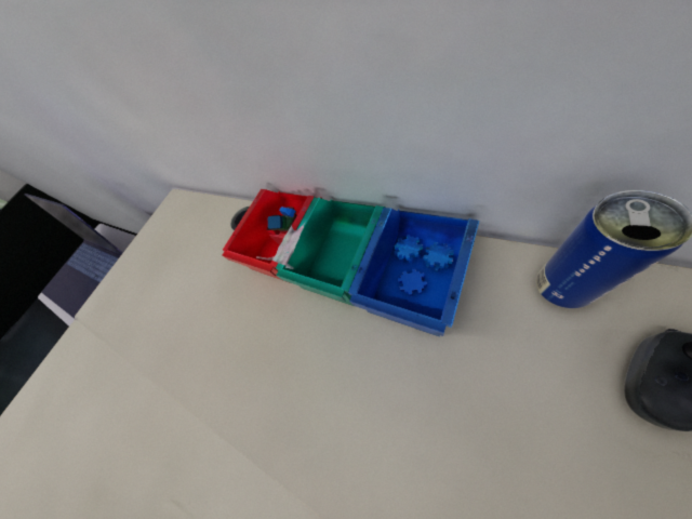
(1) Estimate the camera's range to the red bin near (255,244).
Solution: ~48.2 cm
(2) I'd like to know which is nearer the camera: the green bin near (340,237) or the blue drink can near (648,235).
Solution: the blue drink can
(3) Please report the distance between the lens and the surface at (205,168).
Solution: ~53.6 cm
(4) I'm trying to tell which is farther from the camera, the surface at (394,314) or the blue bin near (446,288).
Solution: the blue bin near (446,288)
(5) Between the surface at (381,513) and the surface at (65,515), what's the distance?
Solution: ~49.1 cm
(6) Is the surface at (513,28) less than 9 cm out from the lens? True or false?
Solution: false
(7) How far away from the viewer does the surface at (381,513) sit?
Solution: ~27.8 cm
